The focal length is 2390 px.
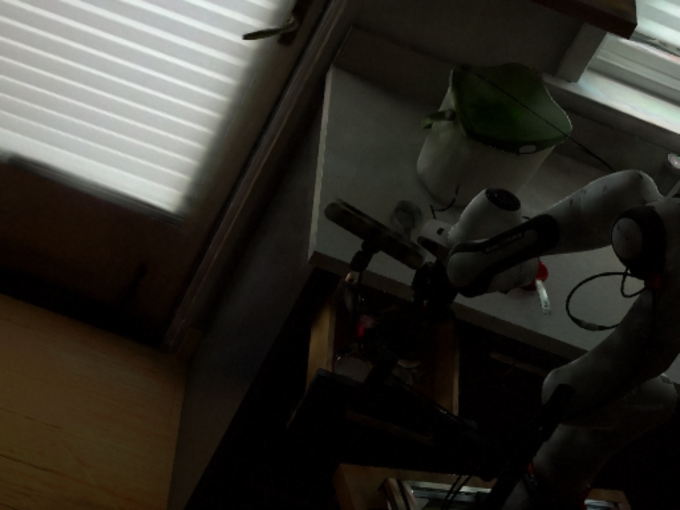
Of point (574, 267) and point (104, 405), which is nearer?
point (574, 267)

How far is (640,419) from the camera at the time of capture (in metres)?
4.100

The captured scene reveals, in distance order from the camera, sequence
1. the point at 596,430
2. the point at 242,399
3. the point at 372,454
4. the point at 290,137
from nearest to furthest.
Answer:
the point at 596,430 < the point at 372,454 < the point at 242,399 < the point at 290,137

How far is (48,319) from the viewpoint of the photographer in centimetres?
548.6

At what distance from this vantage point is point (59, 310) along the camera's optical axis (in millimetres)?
5517

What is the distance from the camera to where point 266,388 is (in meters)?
4.786

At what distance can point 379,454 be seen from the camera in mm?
4461

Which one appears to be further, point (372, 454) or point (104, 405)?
point (104, 405)

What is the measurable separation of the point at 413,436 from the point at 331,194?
1.866ft

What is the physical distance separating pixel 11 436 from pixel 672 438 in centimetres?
142.2

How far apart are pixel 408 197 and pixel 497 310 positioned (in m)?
0.319

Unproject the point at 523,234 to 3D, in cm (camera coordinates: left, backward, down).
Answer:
(-31.5, -410.2, -3.5)

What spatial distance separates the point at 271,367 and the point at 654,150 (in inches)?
39.09

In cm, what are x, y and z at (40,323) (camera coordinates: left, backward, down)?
(68.4, -546.6, 15.6)

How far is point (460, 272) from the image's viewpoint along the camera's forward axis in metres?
4.188

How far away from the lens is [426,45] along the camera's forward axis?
16.419 feet

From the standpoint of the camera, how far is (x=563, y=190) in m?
5.038
